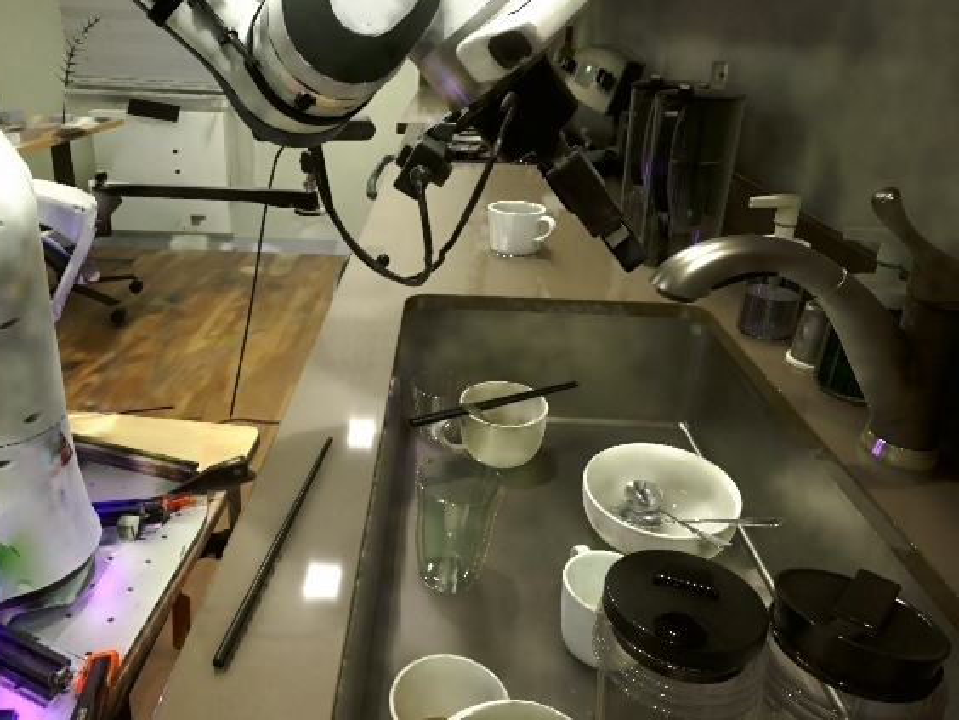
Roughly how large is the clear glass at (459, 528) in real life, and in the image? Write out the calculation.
True size ~ 13.3 cm
Edges: (459, 454), (459, 592)
Size in the image = 592 - 454 = 138 px
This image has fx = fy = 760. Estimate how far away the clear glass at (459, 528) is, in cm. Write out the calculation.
Depth = focal length * true size / size in the image = 760 * 13.3 / 138 = 73.2 cm
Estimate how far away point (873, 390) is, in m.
0.632
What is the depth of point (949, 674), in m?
0.518
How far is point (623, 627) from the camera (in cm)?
44.9
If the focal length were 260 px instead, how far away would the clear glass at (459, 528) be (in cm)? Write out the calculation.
Depth = focal length * true size / size in the image = 260 * 13.3 / 138 = 25.1 cm
